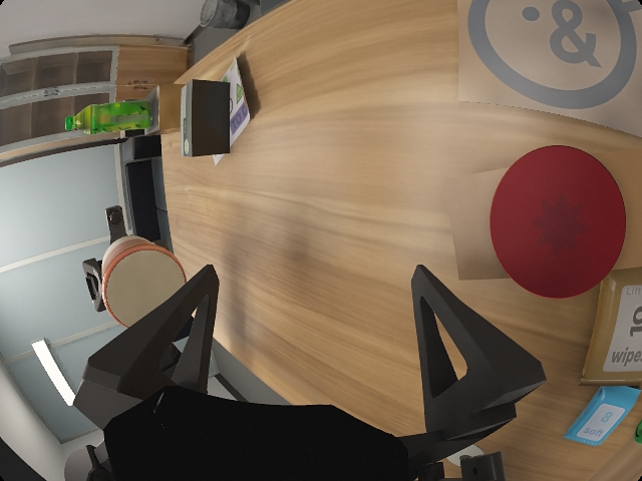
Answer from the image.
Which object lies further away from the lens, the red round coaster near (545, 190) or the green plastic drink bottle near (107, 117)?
green plastic drink bottle
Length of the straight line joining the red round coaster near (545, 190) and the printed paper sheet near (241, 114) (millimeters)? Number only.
435
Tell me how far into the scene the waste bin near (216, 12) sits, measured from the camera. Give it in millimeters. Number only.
1226
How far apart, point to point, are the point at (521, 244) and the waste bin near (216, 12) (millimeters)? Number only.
1980
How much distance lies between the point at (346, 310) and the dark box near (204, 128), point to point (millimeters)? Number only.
369
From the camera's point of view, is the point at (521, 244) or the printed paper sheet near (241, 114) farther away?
printed paper sheet near (241, 114)
